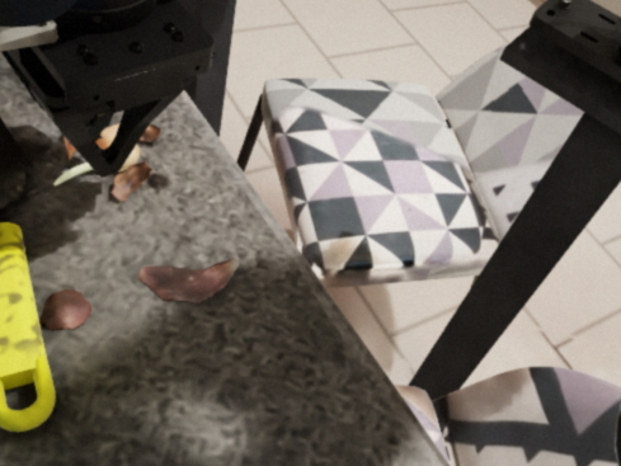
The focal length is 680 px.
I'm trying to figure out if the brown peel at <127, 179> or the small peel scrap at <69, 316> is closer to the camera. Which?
The small peel scrap

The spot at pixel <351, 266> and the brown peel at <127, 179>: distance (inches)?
17.5 inches

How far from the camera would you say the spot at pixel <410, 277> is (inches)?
33.0 inches

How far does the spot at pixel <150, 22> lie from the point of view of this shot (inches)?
11.5 inches

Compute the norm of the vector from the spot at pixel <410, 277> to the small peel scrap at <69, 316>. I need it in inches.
22.3 inches

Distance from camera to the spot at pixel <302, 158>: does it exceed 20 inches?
Yes

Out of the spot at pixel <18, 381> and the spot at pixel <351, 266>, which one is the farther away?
The spot at pixel <351, 266>

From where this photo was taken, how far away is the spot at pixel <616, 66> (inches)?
19.1 inches

